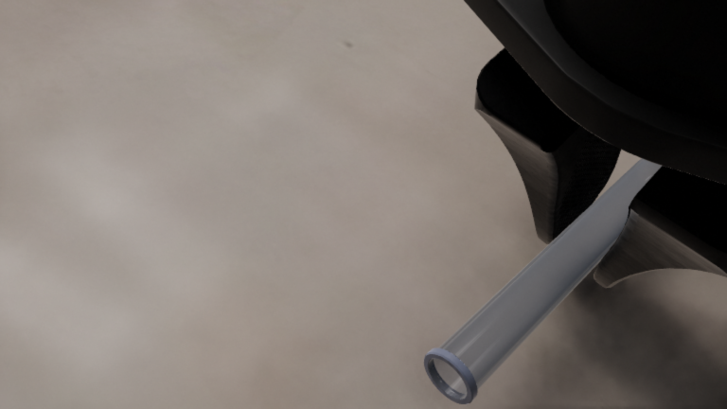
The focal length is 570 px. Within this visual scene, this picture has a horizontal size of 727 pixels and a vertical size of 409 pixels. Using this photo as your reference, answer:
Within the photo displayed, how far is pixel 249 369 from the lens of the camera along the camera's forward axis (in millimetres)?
150

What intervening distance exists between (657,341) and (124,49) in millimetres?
219

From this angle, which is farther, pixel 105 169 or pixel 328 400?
pixel 105 169

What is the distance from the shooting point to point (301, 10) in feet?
0.86

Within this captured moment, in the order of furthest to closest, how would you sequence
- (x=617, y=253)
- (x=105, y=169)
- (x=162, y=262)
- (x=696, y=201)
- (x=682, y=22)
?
(x=105, y=169) > (x=162, y=262) > (x=617, y=253) > (x=696, y=201) > (x=682, y=22)

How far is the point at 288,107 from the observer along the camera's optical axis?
0.714 feet

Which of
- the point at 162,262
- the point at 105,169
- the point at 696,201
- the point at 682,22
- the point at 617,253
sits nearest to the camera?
the point at 682,22

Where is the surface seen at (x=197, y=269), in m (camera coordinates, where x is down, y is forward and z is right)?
(0.019, 0.169, -0.049)

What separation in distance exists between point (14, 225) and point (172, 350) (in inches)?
2.67

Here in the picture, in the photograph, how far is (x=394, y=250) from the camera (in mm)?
178

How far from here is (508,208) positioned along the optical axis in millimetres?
192

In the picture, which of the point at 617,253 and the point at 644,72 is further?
the point at 617,253

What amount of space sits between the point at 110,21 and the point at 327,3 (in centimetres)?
9.5

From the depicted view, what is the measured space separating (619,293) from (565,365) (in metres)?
0.03

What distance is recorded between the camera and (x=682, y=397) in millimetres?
153

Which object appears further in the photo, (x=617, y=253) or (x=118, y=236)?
(x=118, y=236)

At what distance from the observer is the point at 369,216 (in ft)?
0.61

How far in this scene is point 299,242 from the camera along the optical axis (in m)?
0.18

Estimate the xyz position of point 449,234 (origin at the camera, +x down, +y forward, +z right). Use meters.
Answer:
(0.010, 0.183, 0.027)

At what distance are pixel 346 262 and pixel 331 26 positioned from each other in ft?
0.41

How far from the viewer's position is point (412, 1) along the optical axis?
10.73 inches

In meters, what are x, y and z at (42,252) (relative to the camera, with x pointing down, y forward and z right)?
(0.014, 0.169, -0.095)

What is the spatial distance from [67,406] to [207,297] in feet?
0.14
